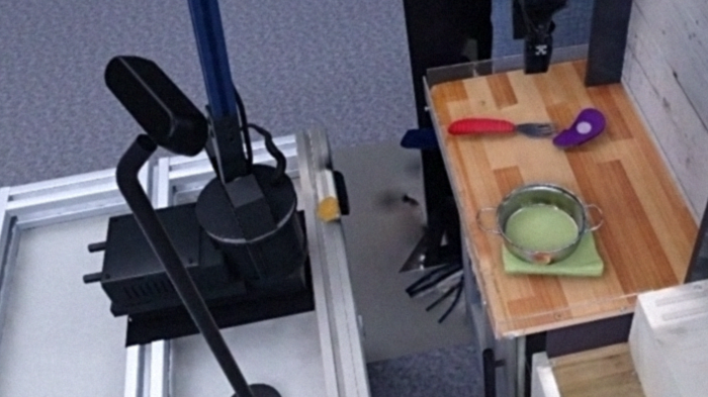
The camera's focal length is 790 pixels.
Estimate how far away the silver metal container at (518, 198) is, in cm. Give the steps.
True size ≈ 9.5 cm
Edges: (508, 192), (576, 248)
Apparent size = √((576 - 508)² + (248 - 192)²) = 88 px
Depth = focal length × true size / apparent size = 790 × 9.5 / 88 = 85.3 cm
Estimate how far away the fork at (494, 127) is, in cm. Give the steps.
True size ≈ 13.1 cm
Edges: (449, 125), (558, 131)
Apparent size = √((558 - 449)² + (131 - 125)²) = 109 px
Depth = focal length × true size / apparent size = 790 × 13.1 / 109 = 94.9 cm
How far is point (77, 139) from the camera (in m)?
1.735
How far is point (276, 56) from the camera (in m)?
1.892
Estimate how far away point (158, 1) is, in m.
2.064
